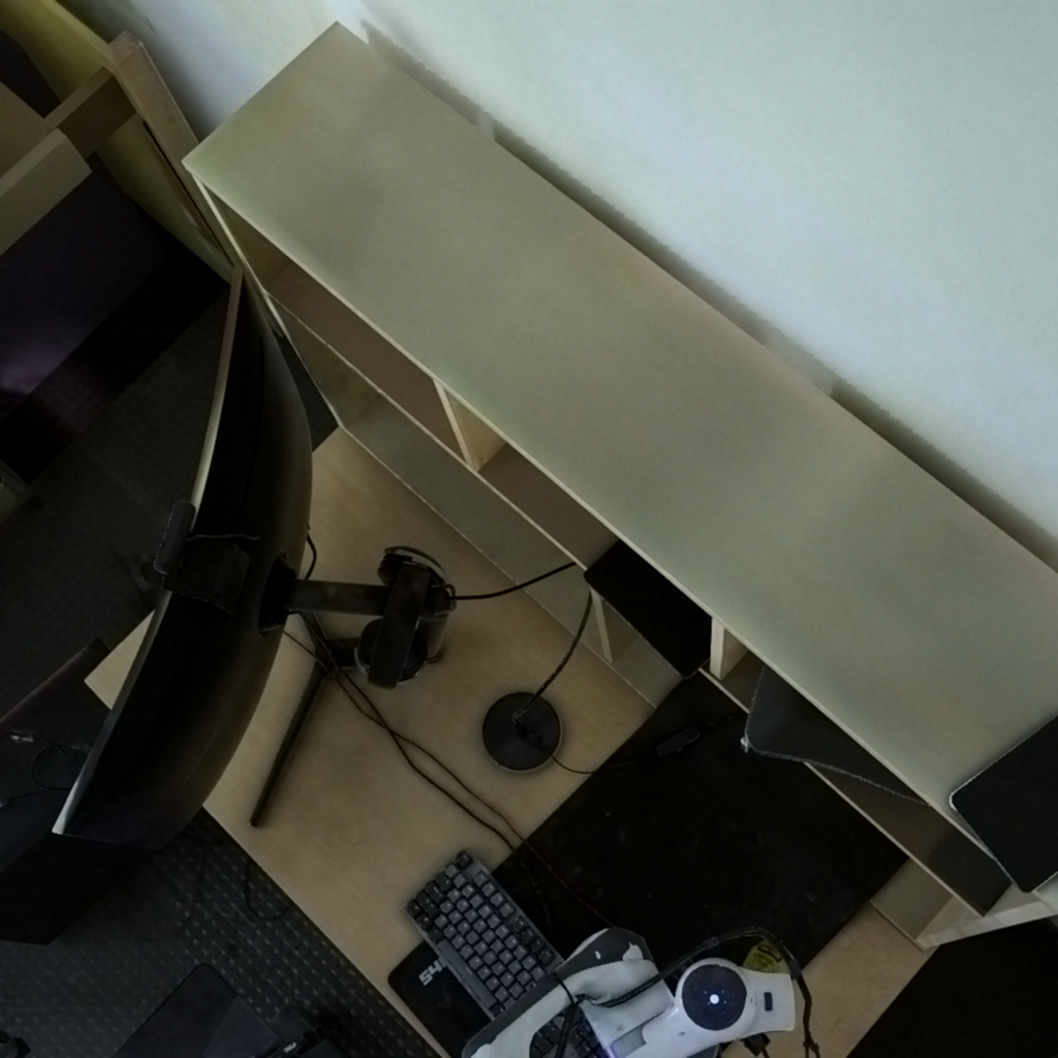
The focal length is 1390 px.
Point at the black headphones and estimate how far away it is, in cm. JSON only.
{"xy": [398, 648], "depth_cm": 187.5}
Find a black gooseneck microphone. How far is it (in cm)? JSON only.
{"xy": [499, 733], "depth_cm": 210.2}
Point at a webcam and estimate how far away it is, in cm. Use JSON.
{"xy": [215, 576], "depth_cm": 167.7}
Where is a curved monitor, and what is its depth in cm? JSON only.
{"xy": [155, 739], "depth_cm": 166.1}
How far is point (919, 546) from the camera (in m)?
1.36
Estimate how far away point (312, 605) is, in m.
1.85
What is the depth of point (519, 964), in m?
1.98
